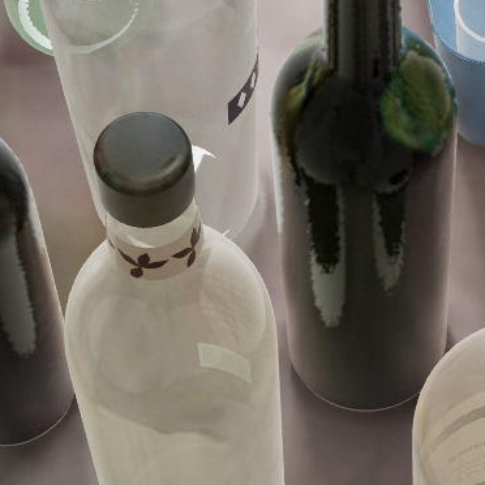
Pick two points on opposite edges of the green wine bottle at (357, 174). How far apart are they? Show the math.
Actual size ≈ 6.8 cm
Opposite edges: (274, 174), (454, 174)
Apparent size = 454 − 274 = 180 px
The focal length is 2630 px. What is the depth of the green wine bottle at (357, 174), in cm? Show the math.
Distance from the camera = focal length × actual size / apparent size = 2630 × 6.8 / 180 = 99.4 cm
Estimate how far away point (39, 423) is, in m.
1.111
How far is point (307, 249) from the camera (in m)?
1.025
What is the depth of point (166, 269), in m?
0.892
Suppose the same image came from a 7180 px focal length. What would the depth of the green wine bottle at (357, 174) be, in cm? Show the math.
Distance from the camera = focal length × actual size / apparent size = 7180 × 6.8 / 180 = 271.2 cm
